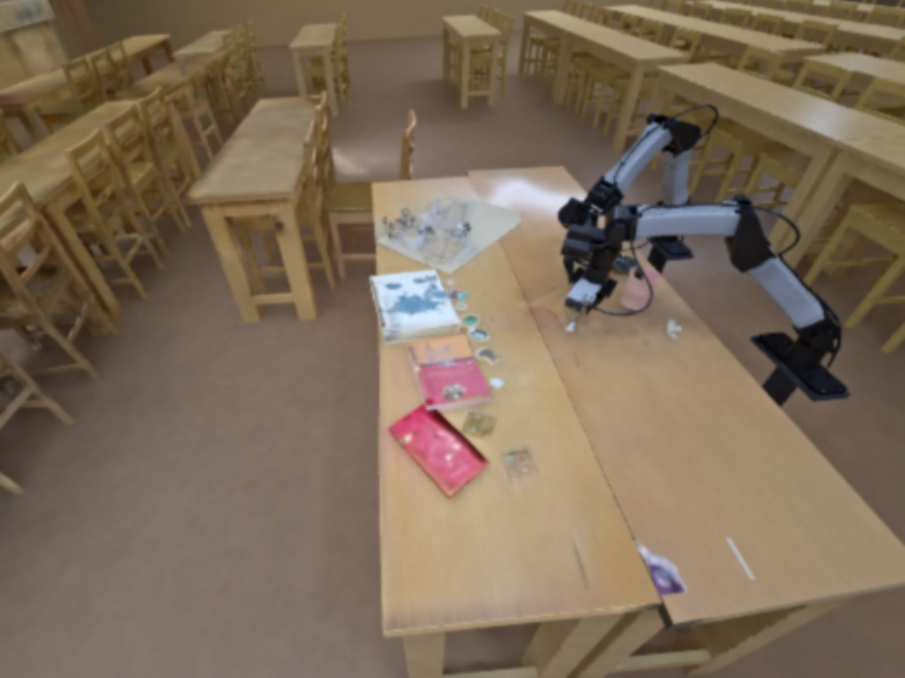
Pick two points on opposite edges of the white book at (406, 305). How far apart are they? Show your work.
Physical size ≈ 21.2 cm
Opposite edges: (376, 311), (448, 298)
Size in the image = √((448 - 376)² + (311 - 298)²) = 73 px
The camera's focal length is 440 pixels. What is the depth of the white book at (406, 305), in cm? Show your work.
Distance from the camera = focal length · physical size / size in the image = 440 · 21.2 / 73 = 127.8 cm
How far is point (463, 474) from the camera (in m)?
0.87
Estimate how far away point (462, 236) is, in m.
1.57
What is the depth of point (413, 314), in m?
1.21
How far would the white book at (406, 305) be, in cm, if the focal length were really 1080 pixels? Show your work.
Distance from the camera = focal length · physical size / size in the image = 1080 · 21.2 / 73 = 313.6 cm
